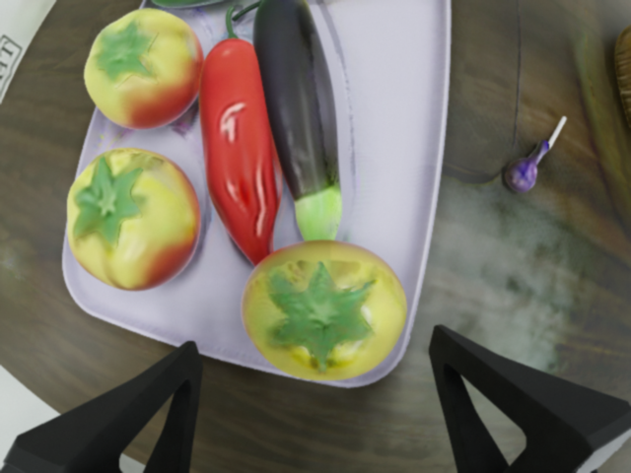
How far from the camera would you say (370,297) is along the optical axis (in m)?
0.12

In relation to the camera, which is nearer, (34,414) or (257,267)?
(257,267)

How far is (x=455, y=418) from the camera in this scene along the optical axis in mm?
86

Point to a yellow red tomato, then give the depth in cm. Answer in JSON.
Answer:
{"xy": [360, 301], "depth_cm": 11.6}

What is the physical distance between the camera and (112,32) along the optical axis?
0.11m

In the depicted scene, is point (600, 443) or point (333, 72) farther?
point (333, 72)

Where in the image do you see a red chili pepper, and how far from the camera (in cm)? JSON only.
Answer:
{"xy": [254, 192], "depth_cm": 14.4}

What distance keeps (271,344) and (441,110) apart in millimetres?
155

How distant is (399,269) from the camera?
6.85 inches

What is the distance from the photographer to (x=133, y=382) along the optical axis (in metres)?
0.07

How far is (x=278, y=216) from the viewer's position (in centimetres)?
17.4

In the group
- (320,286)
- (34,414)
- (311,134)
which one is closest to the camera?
(320,286)

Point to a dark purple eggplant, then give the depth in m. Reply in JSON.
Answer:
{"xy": [314, 105], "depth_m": 0.143}

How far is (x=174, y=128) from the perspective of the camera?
0.17m

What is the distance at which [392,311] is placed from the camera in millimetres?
120

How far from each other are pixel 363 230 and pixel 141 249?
114 mm

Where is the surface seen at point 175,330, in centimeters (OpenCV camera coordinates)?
(-8.3, 5.6, 17.0)

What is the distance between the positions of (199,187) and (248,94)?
0.203ft

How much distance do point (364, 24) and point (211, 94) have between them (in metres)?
0.12

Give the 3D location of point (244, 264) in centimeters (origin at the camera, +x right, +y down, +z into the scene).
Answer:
(-4.0, 1.6, 17.3)
